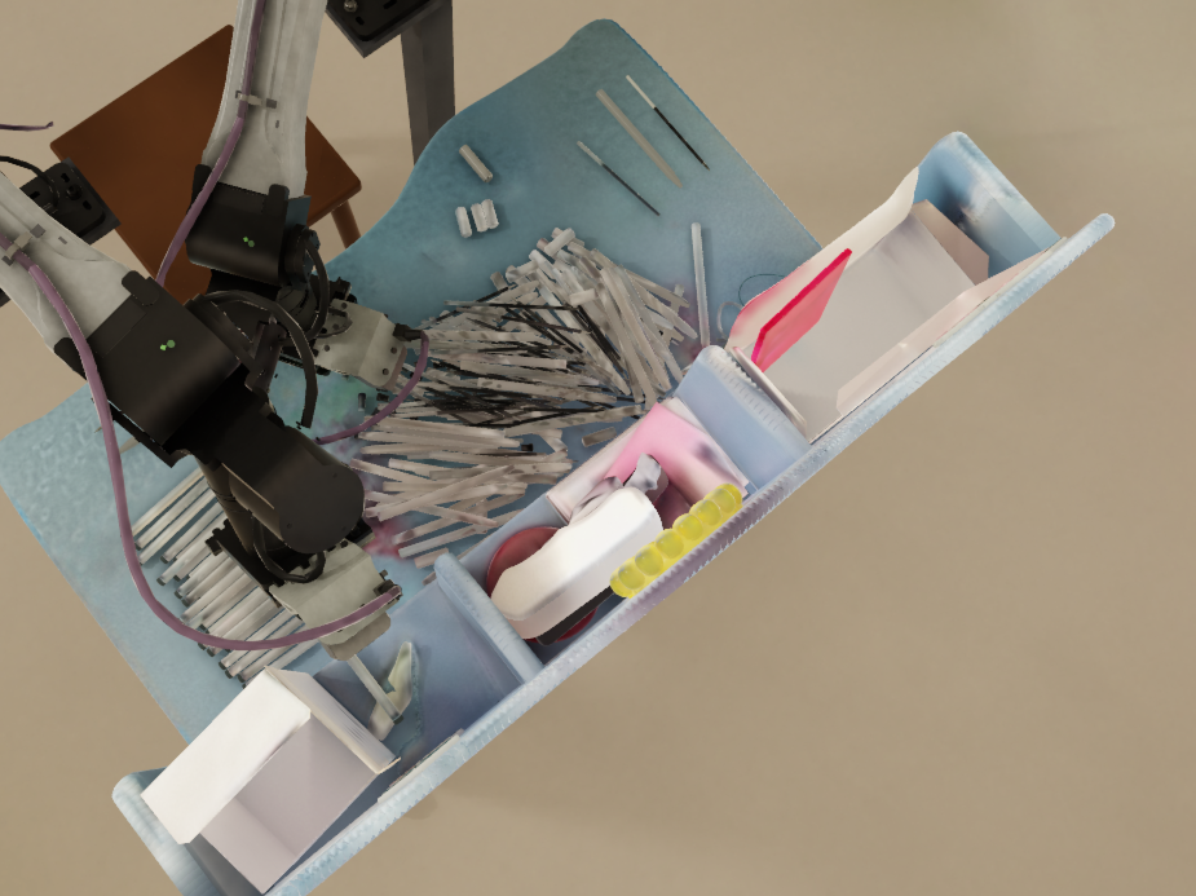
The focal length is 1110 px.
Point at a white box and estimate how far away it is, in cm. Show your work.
Position in the image: (288, 780)
Edge pixels: (208, 841), (339, 704)
Size in the image = √((339 − 208)² + (841 − 704)²) = 190 px
Physical size ≈ 13.1 cm
Distance from the camera = focal length × physical size ÷ size in the image = 1110 × 13.1 ÷ 190 = 76.5 cm
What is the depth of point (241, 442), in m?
0.629
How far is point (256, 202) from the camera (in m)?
0.753
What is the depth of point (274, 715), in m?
0.651
